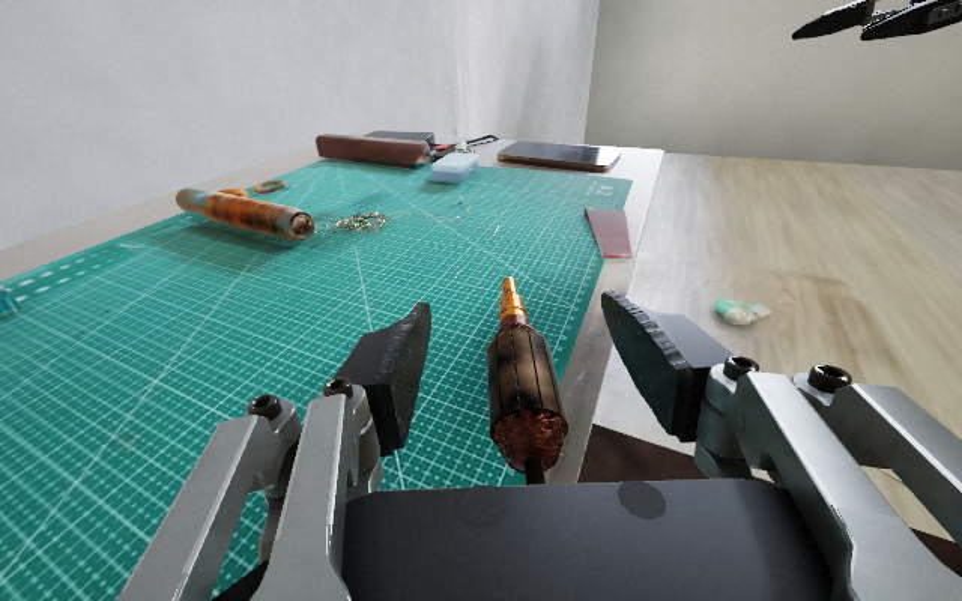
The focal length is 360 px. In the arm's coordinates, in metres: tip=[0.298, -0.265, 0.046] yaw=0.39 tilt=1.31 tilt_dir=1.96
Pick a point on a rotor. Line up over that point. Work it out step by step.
Rotor: pixel (516, 355)
Going straight down, the gripper lands at: (513, 366)
Error right in the image ≈ 0.002 m
Error up in the image ≈ 0.007 m
Image right, in the arm's axes = (cos(yaw), sin(yaw)) = (cos(0.39), sin(0.39)) = (0.925, 0.380)
Image up, in the arm's axes = (-sin(yaw), cos(yaw)) = (-0.380, 0.925)
Move = error right × image right + error up × image up = 0.002 × (0.925, 0.380) + 0.007 × (-0.380, 0.925) = (-0.001, 0.007) m
New position = tip + move = (0.298, -0.265) + (-0.001, 0.007) = (0.297, -0.258) m
Distance to move = √((-0.001)² + 0.007²) = 0.007 m
Already lined up (within 0.02 m)? 0.007 < 0.02, so yes
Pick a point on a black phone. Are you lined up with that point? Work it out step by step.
Black phone: pixel (574, 160)
Going straight down, the gripper lands at: (513, 366)
Error right in the image ≈ 0.109 m
Error up in the image ≈ 0.376 m
Image right, in the arm's axes = (cos(yaw), sin(yaw)) = (cos(0.39), sin(0.39)) = (0.925, 0.380)
Image up, in the arm's axes = (-sin(yaw), cos(yaw)) = (-0.380, 0.925)
Move = error right × image right + error up × image up = 0.109 × (0.925, 0.380) + 0.376 × (-0.380, 0.925) = (-0.042, 0.389) m
New position = tip + move = (0.298, -0.265) + (-0.042, 0.389) = (0.256, 0.124) m
Distance to move = √((-0.042)² + 0.389²) = 0.391 m
Lined up (within 0.02 m)? 0.391 ≥ 0.02, so no
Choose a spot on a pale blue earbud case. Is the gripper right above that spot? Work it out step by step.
Pale blue earbud case: pixel (459, 172)
Going straight down, the gripper lands at: (513, 366)
Error right in the image ≈ -0.039 m
Error up in the image ≈ 0.338 m
Image right, in the arm's axes = (cos(yaw), sin(yaw)) = (cos(0.39), sin(0.39)) = (0.925, 0.380)
Image up, in the arm's axes = (-sin(yaw), cos(yaw)) = (-0.380, 0.925)
Move = error right × image right + error up × image up = -0.039 × (0.925, 0.380) + 0.338 × (-0.380, 0.925) = (-0.165, 0.298) m
New position = tip + move = (0.298, -0.265) + (-0.165, 0.298) = (0.133, 0.033) m
Distance to move = √((-0.165)² + 0.298²) = 0.341 m
Lined up (within 0.02 m)? 0.341 ≥ 0.02, so no
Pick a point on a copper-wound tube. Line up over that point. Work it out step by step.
Copper-wound tube: pixel (245, 218)
Going straight down, the gripper lands at: (513, 366)
Error right in the image ≈ -0.233 m
Error up in the image ≈ 0.211 m
Image right, in the arm's axes = (cos(yaw), sin(yaw)) = (cos(0.39), sin(0.39)) = (0.925, 0.380)
Image up, in the arm's axes = (-sin(yaw), cos(yaw)) = (-0.380, 0.925)
Move = error right × image right + error up × image up = -0.233 × (0.925, 0.380) + 0.211 × (-0.380, 0.925) = (-0.296, 0.107) m
New position = tip + move = (0.298, -0.265) + (-0.296, 0.107) = (0.002, -0.158) m
Distance to move = √((-0.296)² + 0.107²) = 0.315 m
Already lined up (within 0.02 m)? 0.315 ≥ 0.02, so no
